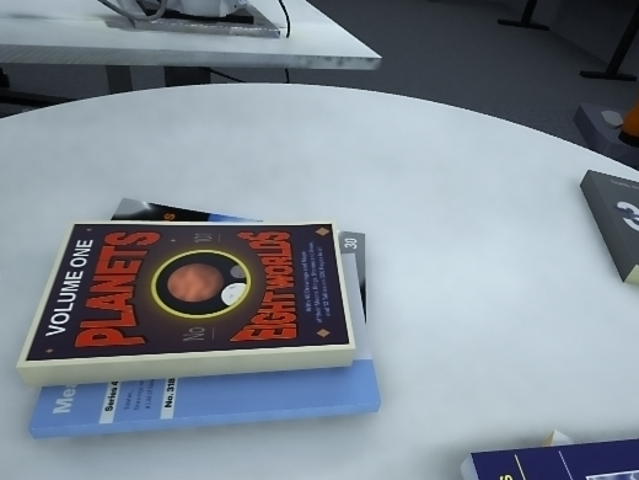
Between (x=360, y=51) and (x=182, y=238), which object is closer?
(x=182, y=238)

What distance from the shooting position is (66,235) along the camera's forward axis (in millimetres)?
381

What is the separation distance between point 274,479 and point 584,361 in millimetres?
297

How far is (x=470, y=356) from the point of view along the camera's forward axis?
1.302ft

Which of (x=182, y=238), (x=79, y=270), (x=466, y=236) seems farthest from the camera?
(x=466, y=236)

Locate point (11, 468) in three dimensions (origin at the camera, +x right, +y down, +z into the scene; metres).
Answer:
(-0.173, 0.135, 0.303)

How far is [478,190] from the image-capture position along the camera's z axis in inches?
24.94

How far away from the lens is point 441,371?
1.252ft

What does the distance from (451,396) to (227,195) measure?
32.5cm

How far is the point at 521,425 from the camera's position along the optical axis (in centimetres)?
34.5

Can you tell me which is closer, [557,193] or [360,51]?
[557,193]

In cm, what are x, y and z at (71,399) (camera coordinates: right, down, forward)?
(-14.5, 9.9, 31.2)

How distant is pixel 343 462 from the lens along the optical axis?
31.4 centimetres

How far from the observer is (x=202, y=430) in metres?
0.328

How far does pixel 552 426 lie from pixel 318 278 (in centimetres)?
22.2

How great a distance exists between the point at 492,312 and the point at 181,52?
607 mm

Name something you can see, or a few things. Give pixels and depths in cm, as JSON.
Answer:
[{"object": "dark brown book", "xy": [272, 307], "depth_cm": 34.5}]

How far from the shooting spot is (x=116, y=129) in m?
0.630
